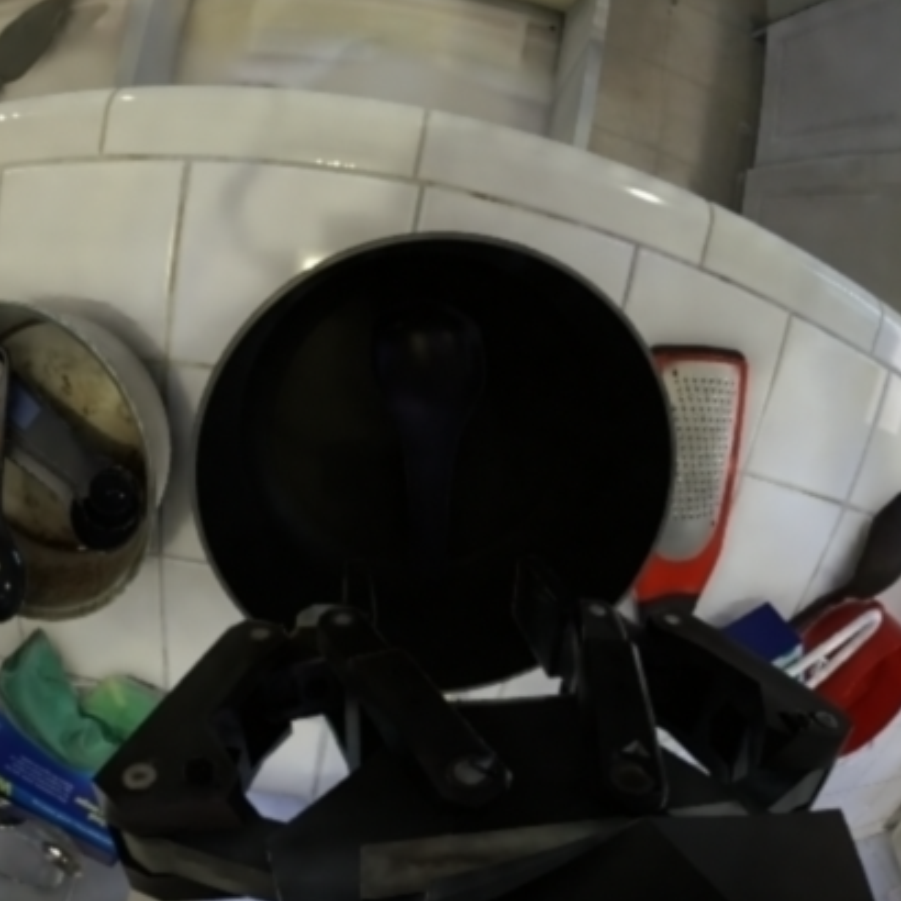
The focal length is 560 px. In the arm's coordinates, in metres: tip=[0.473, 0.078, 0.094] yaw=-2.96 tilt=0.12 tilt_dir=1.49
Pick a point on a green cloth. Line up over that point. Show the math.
Green cloth: at (27, 677)
Going straight down, the gripper lands at: (416, 476)
Gap right in the picture ≈ -0.250 m
Gap up in the picture ≈ -0.140 m
Picture right, in the arm's axes = (cos(yaw), sin(yaw)) = (cos(-2.96), sin(-2.96)) = (-0.984, -0.181)
Picture up, in the arm's axes = (-sin(yaw), cos(yaw)) = (0.181, -0.984)
Move = gap right * picture right + gap up * picture up = -0.250 * (-0.984, -0.181) + (-0.140) * (0.181, -0.984) = (0.221, 0.183) m
Target = tip + move = (0.473, 0.078) + (0.221, 0.183) = (0.694, 0.261) m
Distance to move = sqrt(0.221^2 + 0.183^2) = 0.287 m
Lined up before moving (within 0.02 m)? 0.287 >= 0.02, so no
